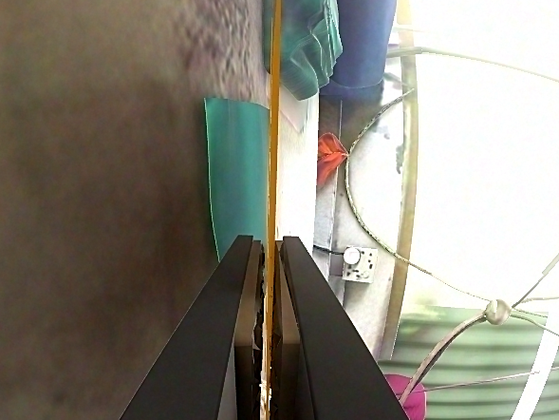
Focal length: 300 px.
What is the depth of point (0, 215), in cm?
6.4
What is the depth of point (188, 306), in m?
0.181
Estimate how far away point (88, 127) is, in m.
0.094
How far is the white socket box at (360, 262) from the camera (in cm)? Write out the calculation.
True size: about 9.1 cm
Edges: (358, 281), (362, 246)
Size in the image = sqrt((362 - 358)^2 + (281 - 246)^2) = 35 px
Distance = focal length * true size / size in the image = 300 * 9.1 / 35 = 78.0 cm
